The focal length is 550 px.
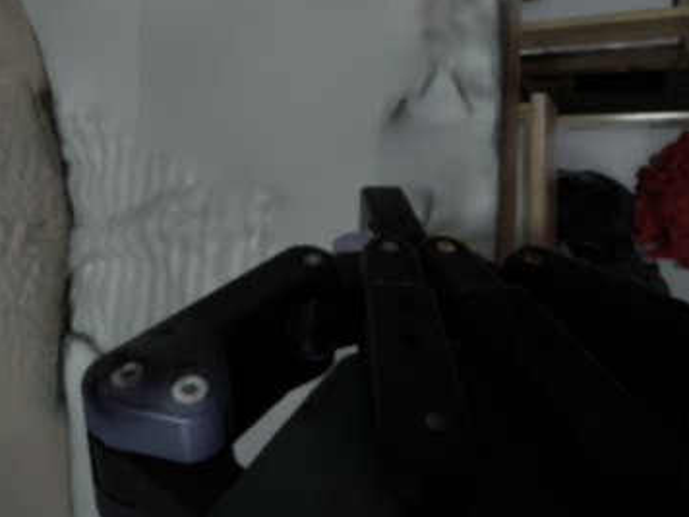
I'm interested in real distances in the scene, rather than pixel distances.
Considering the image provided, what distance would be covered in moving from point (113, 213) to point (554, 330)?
0.486m

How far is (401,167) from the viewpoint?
1.375ft

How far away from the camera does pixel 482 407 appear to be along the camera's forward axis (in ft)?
0.294

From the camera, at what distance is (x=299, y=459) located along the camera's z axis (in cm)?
7.9

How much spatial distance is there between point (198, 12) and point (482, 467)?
44.5cm

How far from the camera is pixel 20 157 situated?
0.484 m

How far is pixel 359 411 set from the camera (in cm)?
8.6

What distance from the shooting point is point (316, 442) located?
8.1 cm

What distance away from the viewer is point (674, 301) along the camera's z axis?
0.381ft

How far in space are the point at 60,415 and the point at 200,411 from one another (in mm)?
546

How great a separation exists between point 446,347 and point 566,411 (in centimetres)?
1.8

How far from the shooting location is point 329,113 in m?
0.408

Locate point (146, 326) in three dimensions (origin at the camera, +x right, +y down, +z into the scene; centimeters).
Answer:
(-18.7, 5.8, 51.0)

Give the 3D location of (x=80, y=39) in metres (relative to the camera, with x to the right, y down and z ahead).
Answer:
(-0.261, -0.216, 0.484)

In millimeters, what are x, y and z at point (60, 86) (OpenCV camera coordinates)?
(-285, -173, 499)

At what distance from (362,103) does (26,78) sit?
0.362m

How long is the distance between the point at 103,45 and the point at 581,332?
0.497 m

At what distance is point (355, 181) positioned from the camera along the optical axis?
42.1cm
